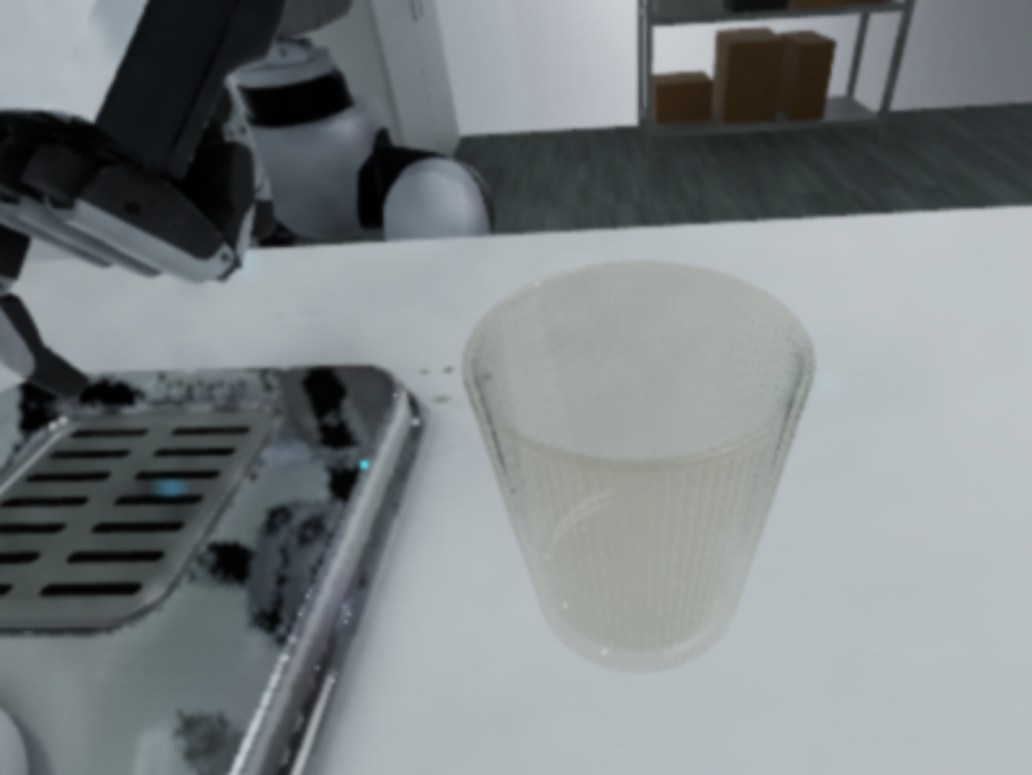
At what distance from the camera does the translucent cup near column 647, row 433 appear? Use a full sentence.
The translucent cup near column 647, row 433 sits 223 mm from the camera.
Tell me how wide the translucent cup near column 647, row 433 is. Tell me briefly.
The translucent cup near column 647, row 433 measures 76 mm across.
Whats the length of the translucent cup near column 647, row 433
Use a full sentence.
The object referred to as the translucent cup near column 647, row 433 is roughly 119 mm long.
